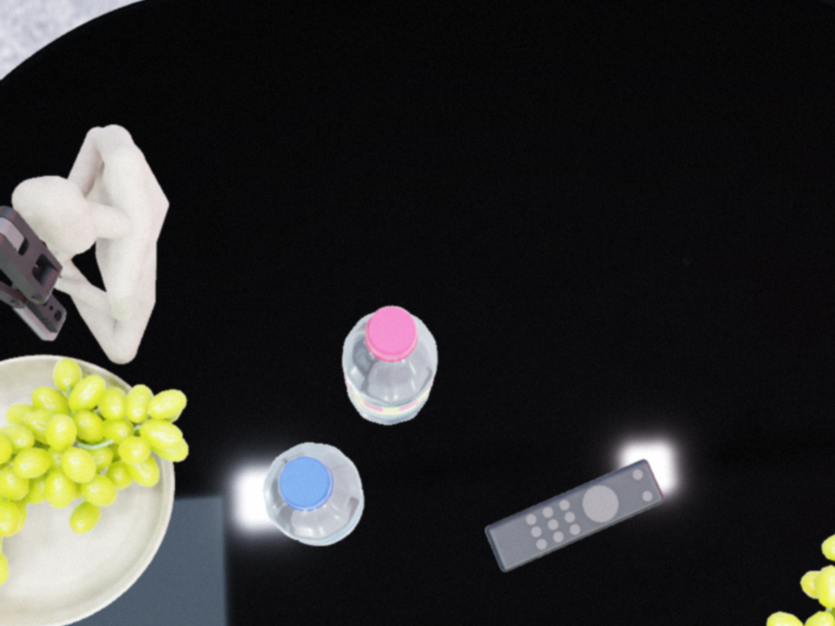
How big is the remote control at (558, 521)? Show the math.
Physical size ≈ 13.8 cm
Endpoints: (493, 550), (656, 478)
Size in the image = √((656 − 493)² + (550 − 478)²) = 178 px
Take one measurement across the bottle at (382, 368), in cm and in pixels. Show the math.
Physical size ≈ 6.0 cm
Endpoints: (343, 368), (435, 370)
Size in the image = √((435 − 343)² + (370 − 368)²) = 92 px
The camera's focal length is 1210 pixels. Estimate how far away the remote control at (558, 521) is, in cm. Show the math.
Distance = focal length × physical size ÷ size in the image = 1210 × 13.8 ÷ 178 = 93.8 cm
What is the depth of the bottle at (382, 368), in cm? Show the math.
Distance = focal length × physical size ÷ size in the image = 1210 × 6.0 ÷ 92 = 78.9 cm
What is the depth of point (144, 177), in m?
0.79
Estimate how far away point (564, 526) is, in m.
0.93
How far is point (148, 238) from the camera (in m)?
0.80
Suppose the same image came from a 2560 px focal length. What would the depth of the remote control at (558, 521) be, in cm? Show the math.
Distance = focal length × physical size ÷ size in the image = 2560 × 13.8 ÷ 178 = 198.5 cm
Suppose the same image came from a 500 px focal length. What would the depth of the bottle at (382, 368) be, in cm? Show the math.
Distance = focal length × physical size ÷ size in the image = 500 × 6.0 ÷ 92 = 32.6 cm
